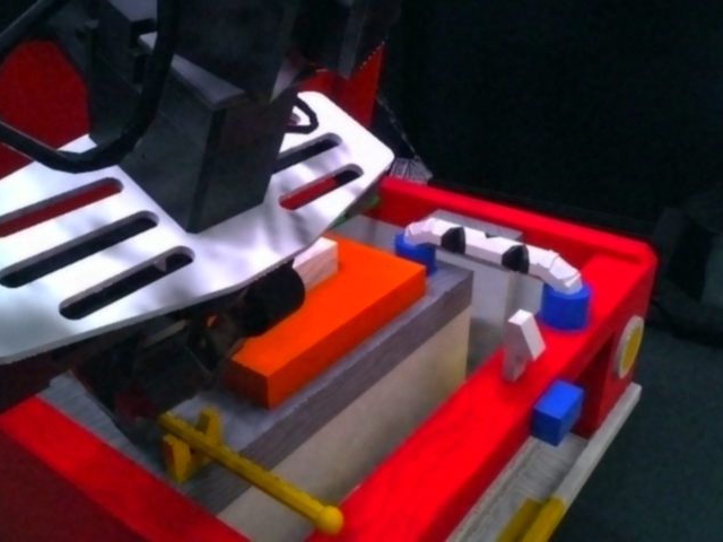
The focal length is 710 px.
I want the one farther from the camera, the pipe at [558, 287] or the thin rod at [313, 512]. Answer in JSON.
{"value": "pipe"}

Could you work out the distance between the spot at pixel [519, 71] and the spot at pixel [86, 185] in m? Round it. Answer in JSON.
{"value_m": 0.77}

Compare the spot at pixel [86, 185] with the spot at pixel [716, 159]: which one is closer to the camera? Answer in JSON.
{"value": "spot at pixel [86, 185]"}

